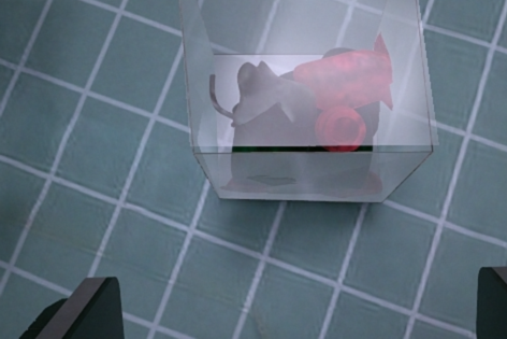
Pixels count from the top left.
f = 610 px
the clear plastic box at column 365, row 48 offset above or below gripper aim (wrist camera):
2.4 inches up
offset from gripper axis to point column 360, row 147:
1.2 inches right, 0.6 inches up
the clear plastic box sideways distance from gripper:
0.9 inches right
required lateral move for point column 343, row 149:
right
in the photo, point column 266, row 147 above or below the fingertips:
above
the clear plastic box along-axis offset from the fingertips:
2.4 inches
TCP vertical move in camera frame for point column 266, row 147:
up
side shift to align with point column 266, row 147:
0.4 inches left
